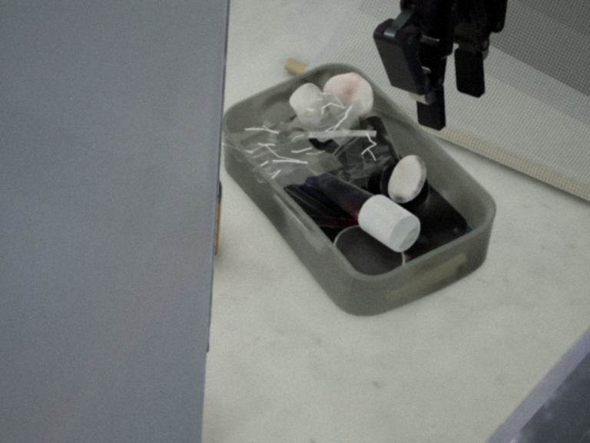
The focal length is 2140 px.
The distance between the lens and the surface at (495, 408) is 5.3 feet.
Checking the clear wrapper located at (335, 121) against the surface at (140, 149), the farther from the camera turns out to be the clear wrapper located at (335, 121).
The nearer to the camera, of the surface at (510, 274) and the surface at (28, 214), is the surface at (28, 214).
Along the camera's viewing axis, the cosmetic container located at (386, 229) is 5.4 feet out.
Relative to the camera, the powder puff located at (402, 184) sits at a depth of 5.6 feet.
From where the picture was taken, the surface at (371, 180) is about 5.7 feet away.
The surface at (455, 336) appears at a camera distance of 5.4 feet.
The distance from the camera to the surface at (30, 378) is 2.4 feet.
